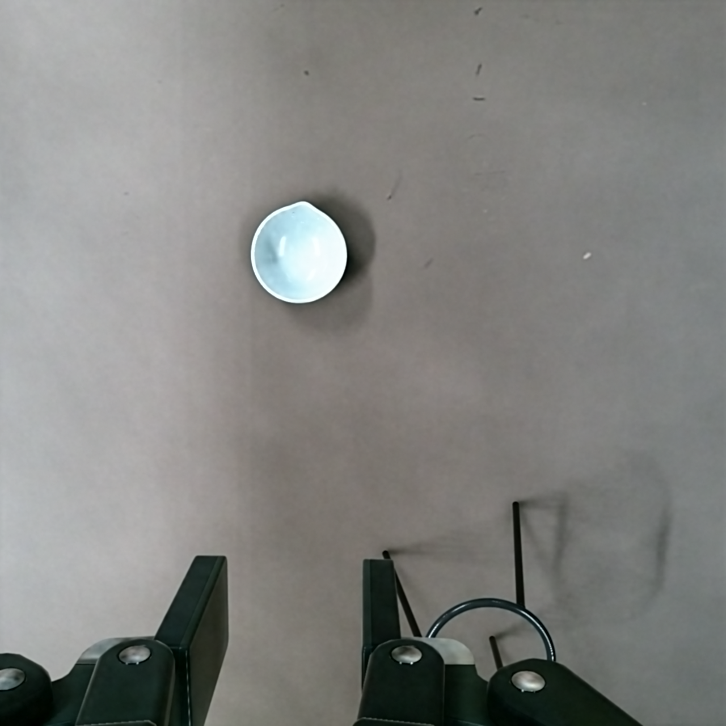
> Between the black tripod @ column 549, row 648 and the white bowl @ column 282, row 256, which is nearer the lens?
The black tripod
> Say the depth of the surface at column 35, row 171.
Around 521 millimetres
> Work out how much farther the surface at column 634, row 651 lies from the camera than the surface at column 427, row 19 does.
Around 78 millimetres
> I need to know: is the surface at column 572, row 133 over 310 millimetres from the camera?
Yes
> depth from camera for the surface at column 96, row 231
Around 527 millimetres
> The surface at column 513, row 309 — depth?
Around 522 millimetres
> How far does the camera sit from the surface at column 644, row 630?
Around 563 millimetres
